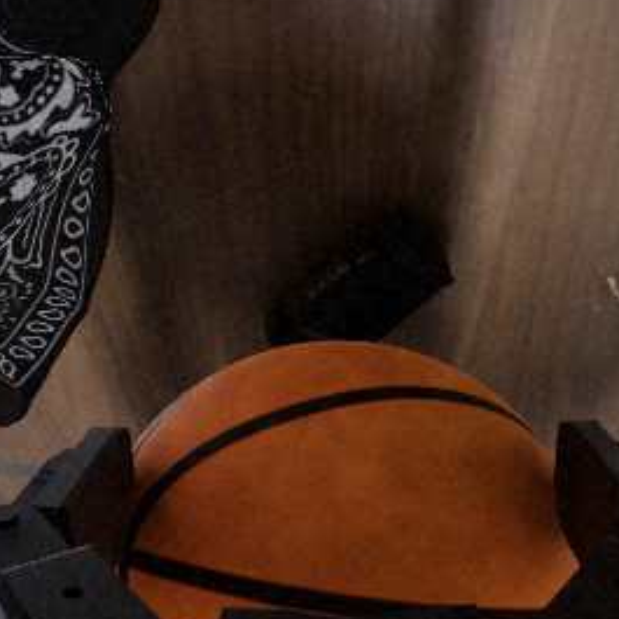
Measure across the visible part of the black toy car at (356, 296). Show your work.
Actual size ≈ 3.2 cm
Edge pixels: (331, 264), (387, 334)
Size in pixels = √((387 − 331)² + (334 − 264)²) = 90 px
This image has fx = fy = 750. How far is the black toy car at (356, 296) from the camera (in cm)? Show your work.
Depth = focal length × actual size / size in pixels = 750 × 3.2 / 90 = 26.7 cm
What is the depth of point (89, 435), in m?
0.133
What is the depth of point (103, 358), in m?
0.322
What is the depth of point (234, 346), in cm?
31.5
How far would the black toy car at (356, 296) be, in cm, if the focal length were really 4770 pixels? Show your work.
Depth = focal length × actual size / size in pixels = 4770 × 3.2 / 90 = 169.6 cm
